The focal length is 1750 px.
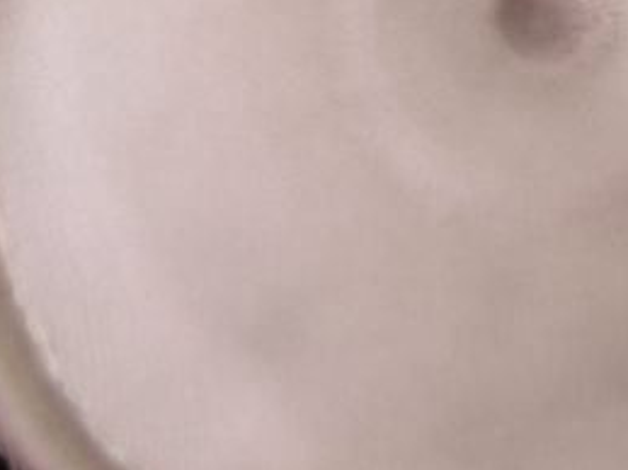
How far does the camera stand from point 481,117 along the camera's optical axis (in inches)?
4.98

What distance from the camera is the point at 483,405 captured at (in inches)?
4.93

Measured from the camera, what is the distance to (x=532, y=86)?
0.126 m

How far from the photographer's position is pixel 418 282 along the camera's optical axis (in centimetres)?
12.7

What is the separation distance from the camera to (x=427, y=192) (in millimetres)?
127

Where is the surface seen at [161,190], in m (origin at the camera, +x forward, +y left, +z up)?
(0.132, 0.011, 0.003)

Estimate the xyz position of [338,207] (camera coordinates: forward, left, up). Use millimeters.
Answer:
(129, -2, 2)

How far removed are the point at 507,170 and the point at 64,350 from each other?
37 mm

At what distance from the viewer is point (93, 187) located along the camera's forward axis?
0.134m

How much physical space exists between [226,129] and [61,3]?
0.057ft

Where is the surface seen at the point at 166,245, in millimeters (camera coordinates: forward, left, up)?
(132, 11, -1)

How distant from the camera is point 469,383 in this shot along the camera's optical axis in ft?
0.411

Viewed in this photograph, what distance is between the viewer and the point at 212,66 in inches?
5.22

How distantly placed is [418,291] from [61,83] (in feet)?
0.105

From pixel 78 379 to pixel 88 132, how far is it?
0.061 ft

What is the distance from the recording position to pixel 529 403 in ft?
0.409
